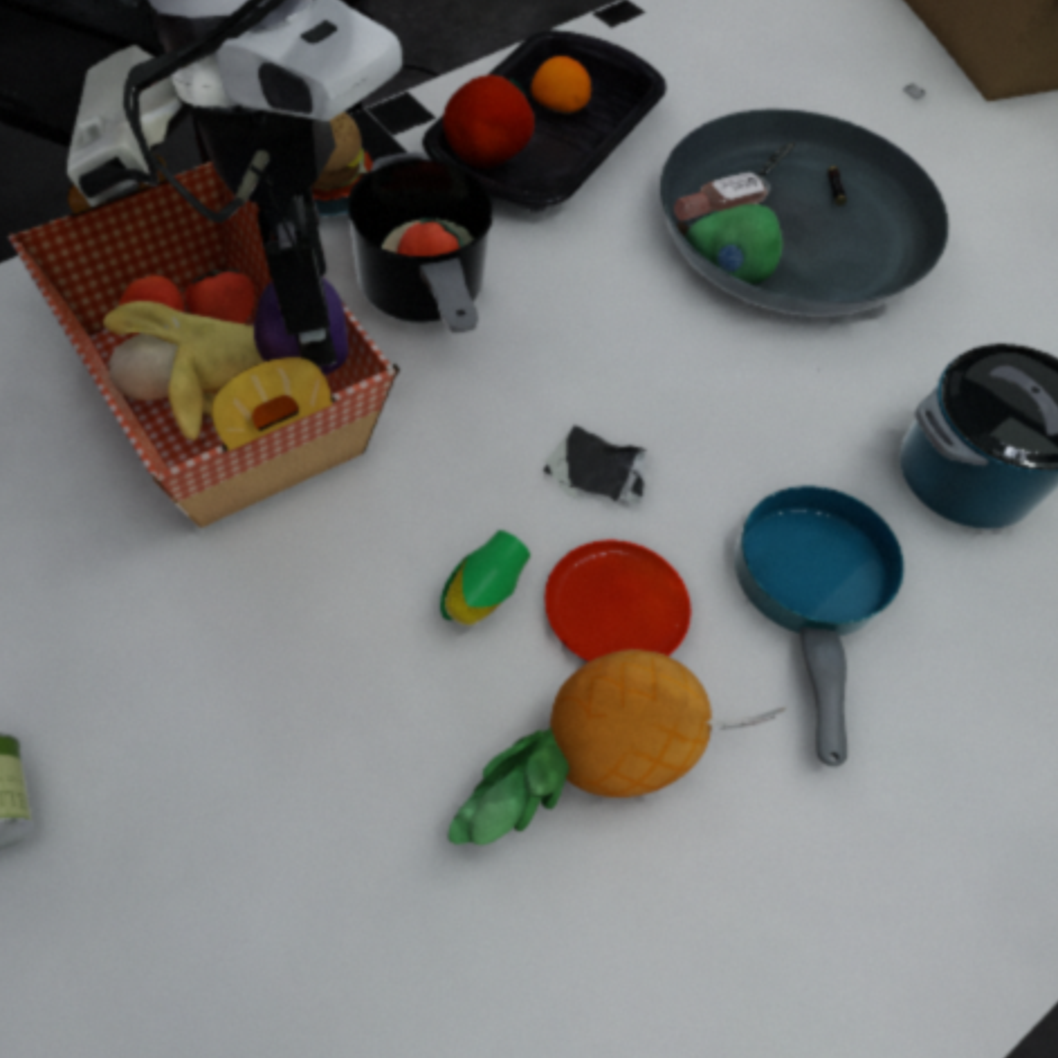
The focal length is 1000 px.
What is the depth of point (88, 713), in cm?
65.6
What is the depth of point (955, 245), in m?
0.902
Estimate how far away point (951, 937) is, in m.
0.598
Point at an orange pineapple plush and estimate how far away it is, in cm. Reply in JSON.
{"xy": [650, 717], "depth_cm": 57.9}
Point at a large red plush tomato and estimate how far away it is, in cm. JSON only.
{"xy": [502, 104], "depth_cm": 86.6}
